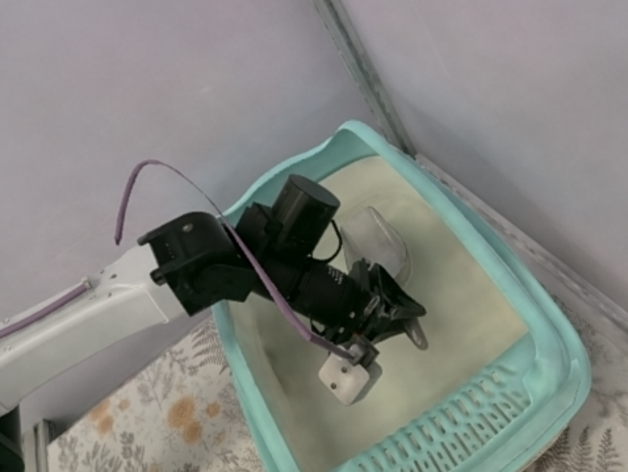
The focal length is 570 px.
Estimate the distance between the camera and the spot at pixel (30, 197).
Options: 628.9 cm | 74.7 cm | 309.2 cm | 152.0 cm
-> 74.7 cm
Which one is closer to the lens, the spot at pixel (561, 209) or the spot at pixel (389, 118), in this image?
Options: the spot at pixel (561, 209) | the spot at pixel (389, 118)
-> the spot at pixel (561, 209)
How far off is the spot at pixel (484, 105) from whoever took this picture?
Options: 57.5 cm | 114.5 cm
-> 57.5 cm
Can you measure the spot at pixel (142, 242) to the spot at pixel (561, 209)?
Options: 61.4 cm | 41.5 cm
-> 41.5 cm
What distance separates the spot at pixel (142, 242) from the camera?
Options: 51.5 cm | 13.2 cm | 101.7 cm | 26.1 cm
-> 51.5 cm
What is the depth value of the spot at pixel (530, 389)?
Options: 49.2 cm | 85.8 cm
-> 49.2 cm
Can you tell how far the spot at pixel (283, 376) is from the camera?
Options: 129.3 cm | 25.4 cm | 75.2 cm | 43.7 cm
-> 75.2 cm
distance the spot at pixel (389, 118) and the spot at pixel (283, 376)
Options: 42.2 cm | 21.1 cm | 10.6 cm | 84.4 cm
-> 42.2 cm
